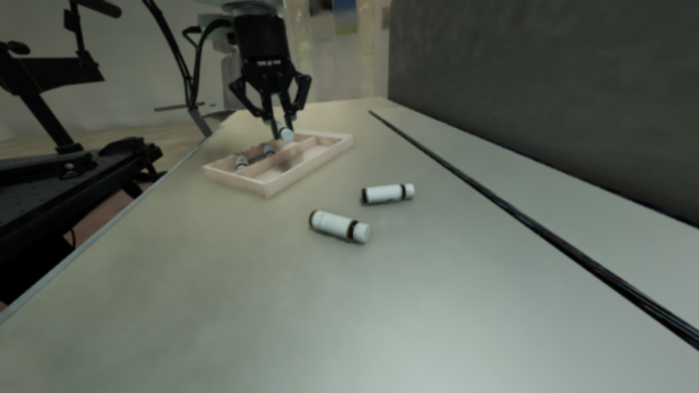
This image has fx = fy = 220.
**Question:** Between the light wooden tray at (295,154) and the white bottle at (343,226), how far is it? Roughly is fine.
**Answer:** 13 inches

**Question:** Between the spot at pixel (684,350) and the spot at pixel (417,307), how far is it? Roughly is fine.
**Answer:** 7 inches

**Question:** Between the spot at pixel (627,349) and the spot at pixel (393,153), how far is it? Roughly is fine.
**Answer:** 17 inches

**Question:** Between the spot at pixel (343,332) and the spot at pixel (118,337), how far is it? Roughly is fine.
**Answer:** 8 inches

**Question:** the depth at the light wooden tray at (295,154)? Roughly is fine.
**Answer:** 21 inches

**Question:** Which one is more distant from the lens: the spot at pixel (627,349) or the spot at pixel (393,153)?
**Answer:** The spot at pixel (393,153)

